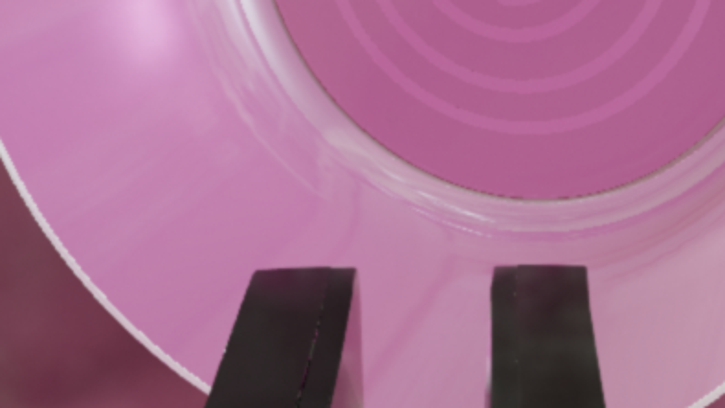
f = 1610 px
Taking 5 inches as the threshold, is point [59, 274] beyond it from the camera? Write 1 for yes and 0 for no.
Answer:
1
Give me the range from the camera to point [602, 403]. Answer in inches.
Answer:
About 3.6 inches.
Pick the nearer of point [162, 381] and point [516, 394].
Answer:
Point [516, 394].
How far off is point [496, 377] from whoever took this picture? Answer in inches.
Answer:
About 3.8 inches.
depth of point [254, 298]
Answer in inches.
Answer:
About 4.2 inches.
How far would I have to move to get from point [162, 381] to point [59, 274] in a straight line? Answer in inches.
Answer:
About 0.8 inches.
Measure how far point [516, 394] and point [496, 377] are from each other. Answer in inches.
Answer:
About 0.1 inches.
